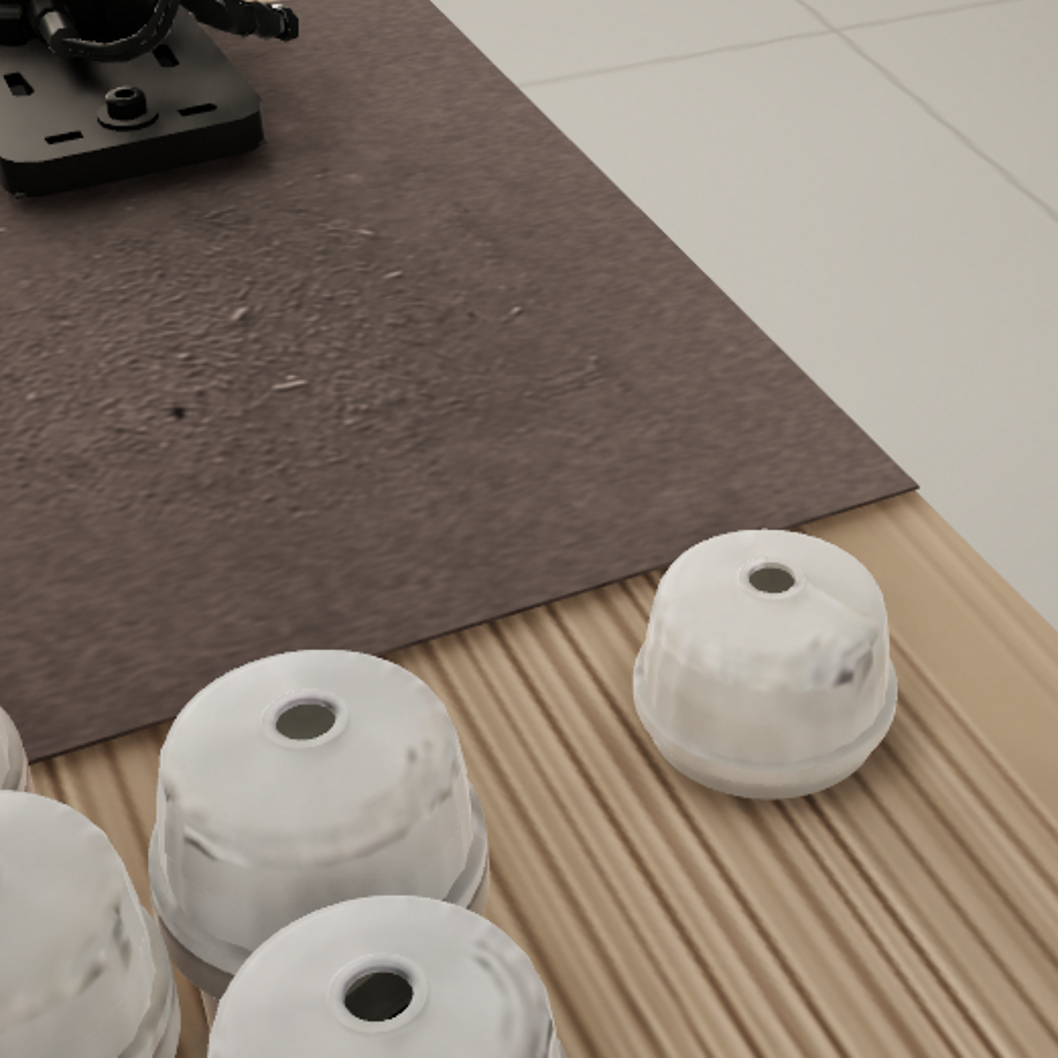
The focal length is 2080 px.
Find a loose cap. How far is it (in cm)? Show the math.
Location: (730, 707)
Edge pixels: (765, 530), (765, 800)
Span in pixels = 800 - 530 = 270 px
True span ≈ 5.0 cm
Depth = focal length × true span / span in pixels = 2080 × 5.0 / 270 = 38.5 cm
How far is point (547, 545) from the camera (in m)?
0.428
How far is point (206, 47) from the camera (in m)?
0.576
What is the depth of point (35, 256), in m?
0.512
